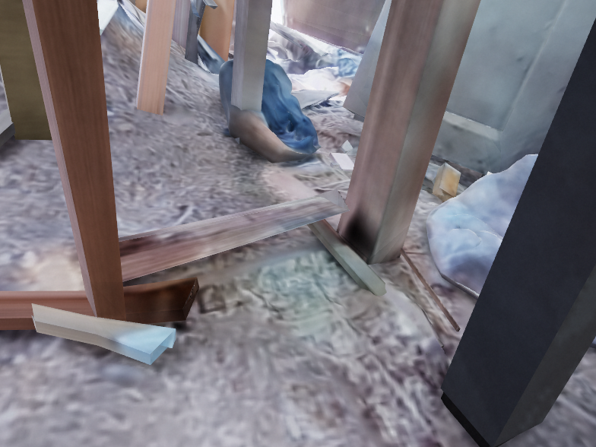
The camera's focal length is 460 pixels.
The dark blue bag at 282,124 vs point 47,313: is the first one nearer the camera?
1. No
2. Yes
1
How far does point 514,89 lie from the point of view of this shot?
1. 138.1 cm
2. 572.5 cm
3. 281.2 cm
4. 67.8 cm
4
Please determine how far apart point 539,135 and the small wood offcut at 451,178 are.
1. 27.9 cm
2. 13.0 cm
2
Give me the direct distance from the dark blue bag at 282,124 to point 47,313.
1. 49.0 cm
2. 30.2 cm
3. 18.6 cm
1
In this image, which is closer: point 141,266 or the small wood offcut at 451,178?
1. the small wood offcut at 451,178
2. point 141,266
2
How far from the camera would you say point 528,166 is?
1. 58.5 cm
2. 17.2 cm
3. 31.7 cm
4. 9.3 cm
1
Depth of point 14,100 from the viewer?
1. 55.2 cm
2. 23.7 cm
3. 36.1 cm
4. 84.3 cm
1
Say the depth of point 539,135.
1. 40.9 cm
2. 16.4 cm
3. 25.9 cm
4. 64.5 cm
4
